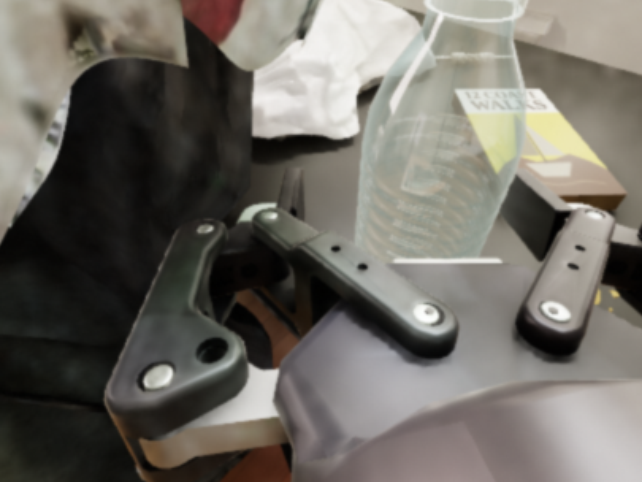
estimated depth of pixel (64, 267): 37 centimeters
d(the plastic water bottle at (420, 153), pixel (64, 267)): 38 centimeters
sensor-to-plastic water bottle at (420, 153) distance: 12 centimeters
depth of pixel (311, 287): 10 centimeters
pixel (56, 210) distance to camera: 29 centimeters
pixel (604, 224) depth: 11 centimeters
